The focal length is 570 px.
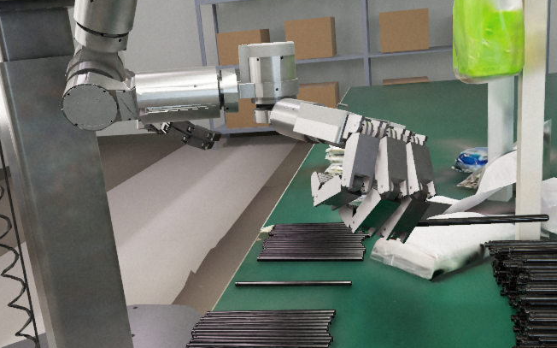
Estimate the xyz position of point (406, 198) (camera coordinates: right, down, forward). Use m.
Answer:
(0.124, 0.024, 0.553)

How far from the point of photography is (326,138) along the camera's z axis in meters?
0.582

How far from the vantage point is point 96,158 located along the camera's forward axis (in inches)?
41.01

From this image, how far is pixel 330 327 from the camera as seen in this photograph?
0.715 meters

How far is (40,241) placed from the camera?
101.0 cm

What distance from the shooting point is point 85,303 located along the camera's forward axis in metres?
1.070

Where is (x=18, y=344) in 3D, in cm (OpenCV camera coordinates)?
(-60.2, 39.3, 132.0)

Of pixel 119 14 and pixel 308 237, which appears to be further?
pixel 308 237

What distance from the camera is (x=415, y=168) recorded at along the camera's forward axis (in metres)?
0.552

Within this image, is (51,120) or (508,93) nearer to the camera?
(51,120)

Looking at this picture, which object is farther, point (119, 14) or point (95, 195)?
point (95, 195)

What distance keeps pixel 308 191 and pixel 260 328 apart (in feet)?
2.086

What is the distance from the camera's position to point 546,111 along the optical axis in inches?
80.48

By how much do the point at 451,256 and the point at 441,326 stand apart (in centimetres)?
14.6

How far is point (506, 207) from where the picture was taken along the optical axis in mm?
1091

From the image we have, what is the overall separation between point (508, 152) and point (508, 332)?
0.512 m

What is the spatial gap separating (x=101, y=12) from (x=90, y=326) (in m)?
0.616
